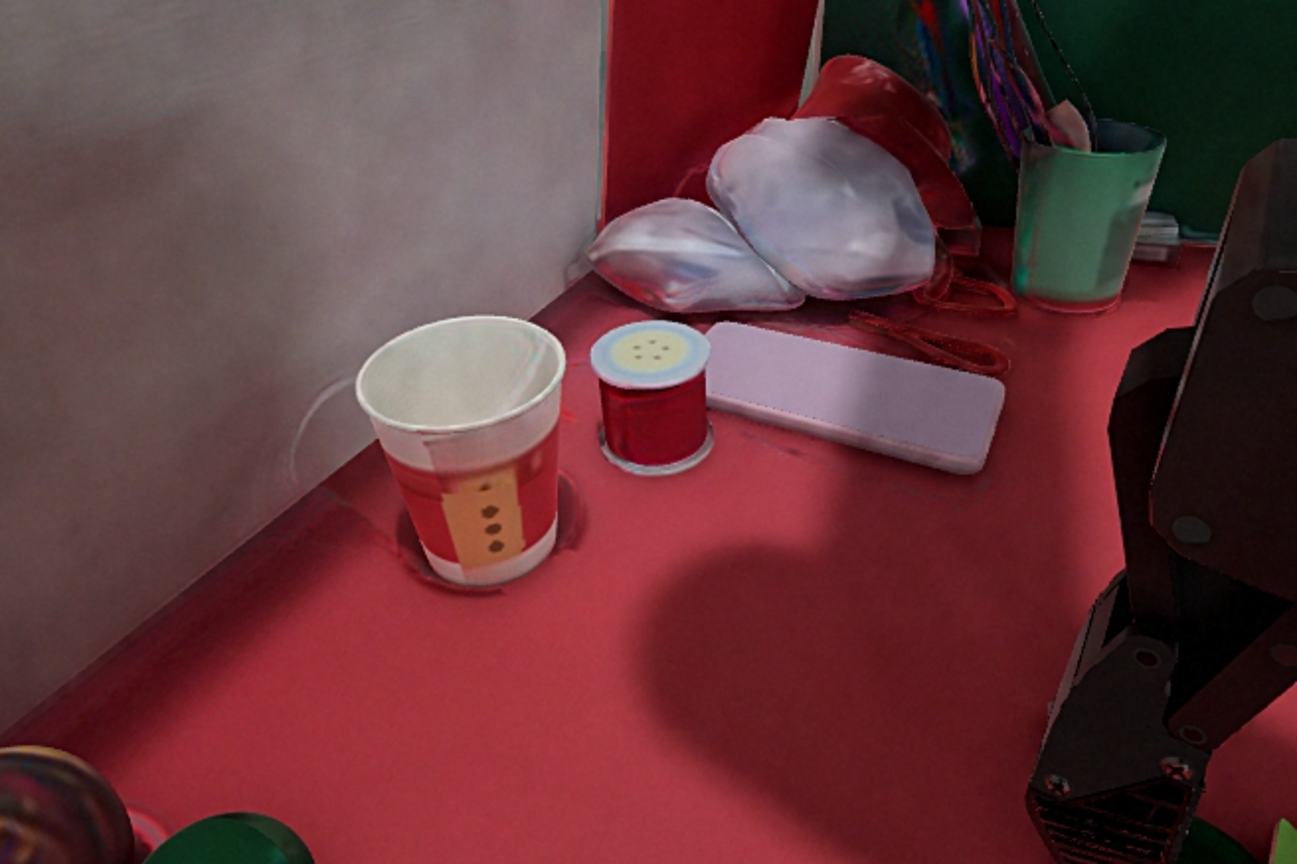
length the red thread spool please
Use meters. Use a full sentence. -> The object referred to as the red thread spool is roughly 0.068 m long.
Give me the width of the red thread spool, please. Use meters. Use a full sentence. -> Side to side, the width of the red thread spool is about 0.044 m.
Exceeds 0.08 m in width: the white plastic bag at x=772, y=242? Return a boolean. -> true
how long is the thing, the paper cup at x=467, y=465
Use meters. Use a full sentence. -> The true length of the paper cup at x=467, y=465, not its pixel size, is 0.098 m.
